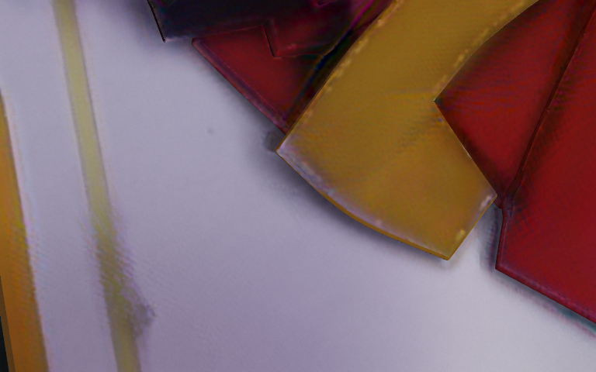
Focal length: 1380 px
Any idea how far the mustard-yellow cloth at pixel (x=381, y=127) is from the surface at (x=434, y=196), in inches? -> approx. 2.1 inches
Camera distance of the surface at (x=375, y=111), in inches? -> approx. 31.1 inches
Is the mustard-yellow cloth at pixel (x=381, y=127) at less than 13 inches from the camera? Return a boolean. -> false
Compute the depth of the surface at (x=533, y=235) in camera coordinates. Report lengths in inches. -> approx. 32.1 inches
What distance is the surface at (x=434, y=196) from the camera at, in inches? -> approx. 31.7 inches
